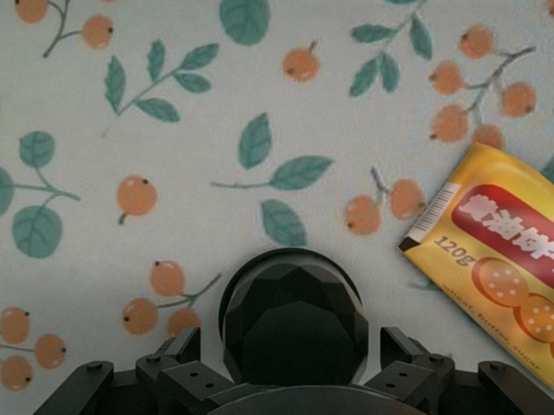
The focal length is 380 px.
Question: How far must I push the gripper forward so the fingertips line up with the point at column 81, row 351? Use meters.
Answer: approximately 0.047m

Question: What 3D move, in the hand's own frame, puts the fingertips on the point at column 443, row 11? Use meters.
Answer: right by 0.097m, up by 0.188m, forward by 0.047m

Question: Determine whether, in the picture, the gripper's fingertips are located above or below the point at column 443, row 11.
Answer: below

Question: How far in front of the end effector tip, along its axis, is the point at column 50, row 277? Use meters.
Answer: approximately 0.046m

